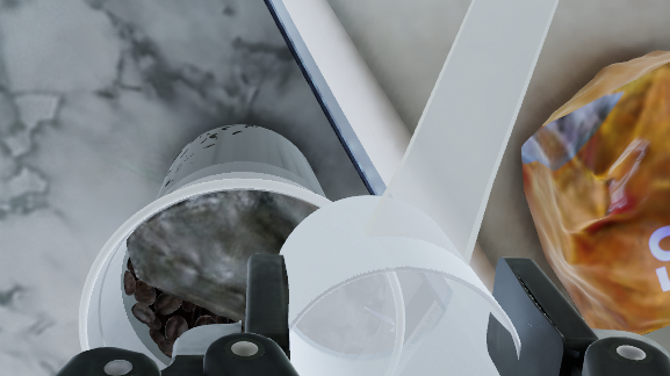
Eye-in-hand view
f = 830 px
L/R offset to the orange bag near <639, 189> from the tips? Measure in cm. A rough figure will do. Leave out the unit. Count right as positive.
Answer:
11
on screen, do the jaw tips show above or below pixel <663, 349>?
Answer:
above
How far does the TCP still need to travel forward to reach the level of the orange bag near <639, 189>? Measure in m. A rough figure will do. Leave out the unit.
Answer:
0.12
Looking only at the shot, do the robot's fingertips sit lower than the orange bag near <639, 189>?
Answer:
yes
